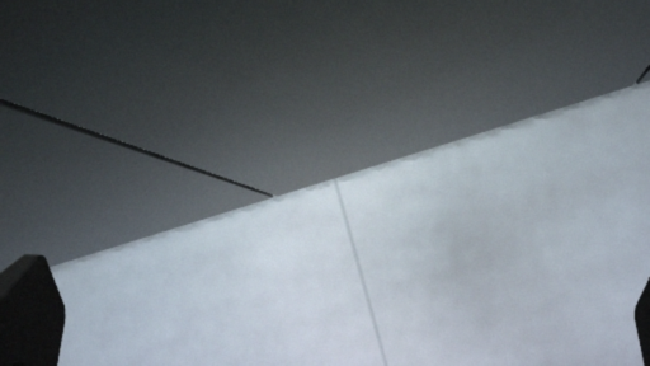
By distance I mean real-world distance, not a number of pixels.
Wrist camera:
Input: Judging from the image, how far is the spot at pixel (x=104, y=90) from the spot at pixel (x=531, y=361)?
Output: Around 622 millimeters.
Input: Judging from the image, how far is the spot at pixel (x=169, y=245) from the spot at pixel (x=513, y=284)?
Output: Around 449 millimeters.
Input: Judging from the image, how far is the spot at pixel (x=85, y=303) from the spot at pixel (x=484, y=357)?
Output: Around 535 millimeters.
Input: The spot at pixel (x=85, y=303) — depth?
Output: Approximately 947 millimeters.
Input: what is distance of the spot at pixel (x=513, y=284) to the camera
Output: Its depth is about 823 millimeters.
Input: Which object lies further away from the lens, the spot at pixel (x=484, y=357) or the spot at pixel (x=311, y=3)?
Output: The spot at pixel (x=484, y=357), I'd say.
